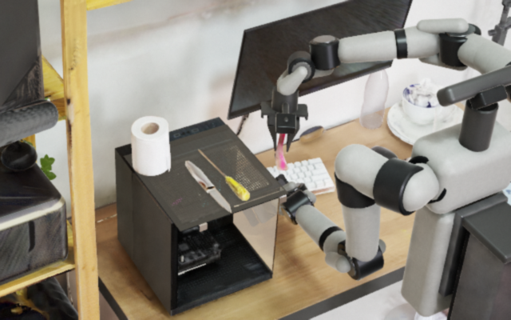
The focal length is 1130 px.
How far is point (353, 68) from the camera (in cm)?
287.1
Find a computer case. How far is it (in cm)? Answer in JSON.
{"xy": [256, 180], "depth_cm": 248.6}
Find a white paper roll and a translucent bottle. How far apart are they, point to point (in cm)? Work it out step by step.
White paper roll: at (156, 154), depth ≈ 244.3 cm
Translucent bottle: at (371, 106), depth ≈ 309.1 cm
Gap in the image plane ≈ 54.8 cm
Depth gap = 309.1 − 244.3 = 64.8 cm
Straight-line distance = √(gap in the image plane² + depth gap²) = √(54.8² + 64.8²) = 84.9 cm
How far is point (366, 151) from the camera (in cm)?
213.7
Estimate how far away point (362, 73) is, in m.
2.91
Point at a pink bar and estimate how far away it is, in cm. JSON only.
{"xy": [281, 162], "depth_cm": 246.8}
